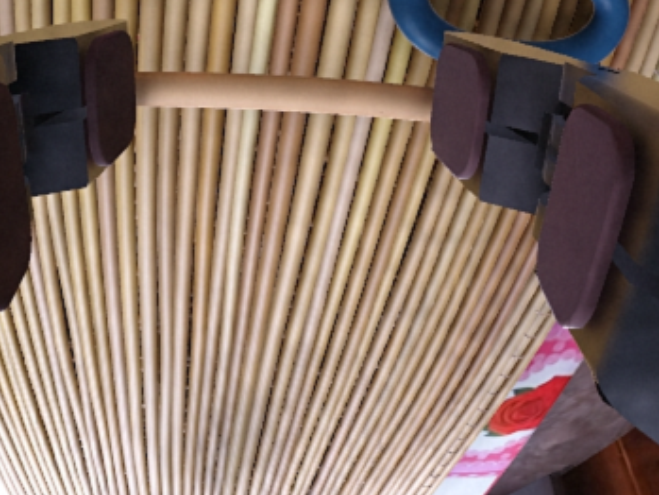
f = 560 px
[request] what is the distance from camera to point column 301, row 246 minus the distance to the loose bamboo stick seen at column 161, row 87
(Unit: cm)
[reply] 8.0 cm.
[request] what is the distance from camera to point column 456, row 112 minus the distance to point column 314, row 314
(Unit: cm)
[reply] -11.9 cm.
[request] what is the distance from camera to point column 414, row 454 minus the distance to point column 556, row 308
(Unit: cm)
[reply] 25.1 cm.
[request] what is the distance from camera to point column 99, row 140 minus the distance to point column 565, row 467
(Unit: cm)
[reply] -91.2 cm.
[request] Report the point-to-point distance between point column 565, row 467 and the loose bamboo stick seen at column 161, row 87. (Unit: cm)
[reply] 113.8 cm.
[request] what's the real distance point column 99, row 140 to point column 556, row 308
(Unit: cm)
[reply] 9.4 cm.
